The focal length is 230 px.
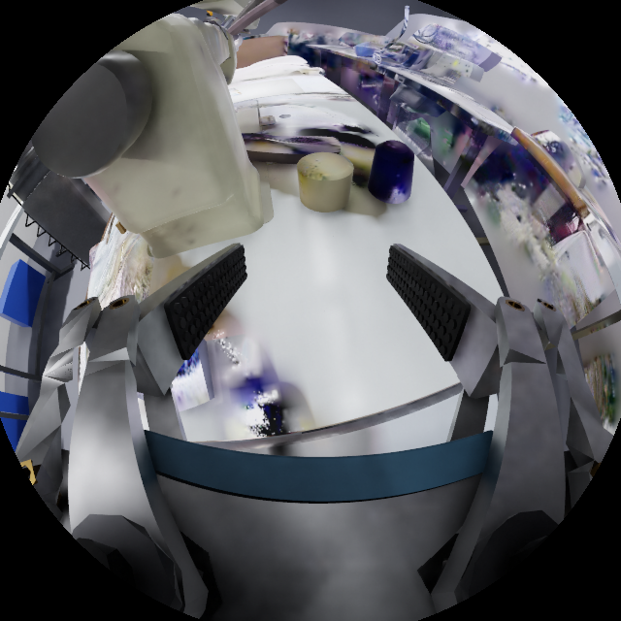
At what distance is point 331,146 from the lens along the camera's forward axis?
26.5cm

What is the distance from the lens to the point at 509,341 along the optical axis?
0.03 meters

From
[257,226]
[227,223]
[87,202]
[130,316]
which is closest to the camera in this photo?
[130,316]

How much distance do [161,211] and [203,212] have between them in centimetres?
4.6

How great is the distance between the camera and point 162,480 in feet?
0.05

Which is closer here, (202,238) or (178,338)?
(178,338)

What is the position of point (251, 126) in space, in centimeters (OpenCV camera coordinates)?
(-11.7, -36.5, 33.5)

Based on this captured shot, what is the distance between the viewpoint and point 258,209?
0.750ft

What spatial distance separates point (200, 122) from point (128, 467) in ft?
0.54

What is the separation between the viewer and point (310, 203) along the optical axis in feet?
0.75

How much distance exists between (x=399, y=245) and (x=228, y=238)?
7.32 inches

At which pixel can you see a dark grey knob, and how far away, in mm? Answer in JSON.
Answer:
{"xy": [123, 140], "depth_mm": 61}

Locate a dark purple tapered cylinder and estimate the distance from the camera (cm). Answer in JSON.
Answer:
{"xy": [392, 172], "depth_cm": 20.4}

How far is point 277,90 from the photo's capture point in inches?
16.97

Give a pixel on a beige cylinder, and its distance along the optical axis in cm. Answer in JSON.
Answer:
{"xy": [328, 182], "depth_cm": 19.6}

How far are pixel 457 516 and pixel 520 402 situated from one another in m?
0.01

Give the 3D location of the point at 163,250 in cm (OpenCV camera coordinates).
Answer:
(-16.7, -6.8, 21.3)

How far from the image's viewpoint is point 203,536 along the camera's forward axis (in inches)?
0.43

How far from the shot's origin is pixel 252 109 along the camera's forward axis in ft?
1.24
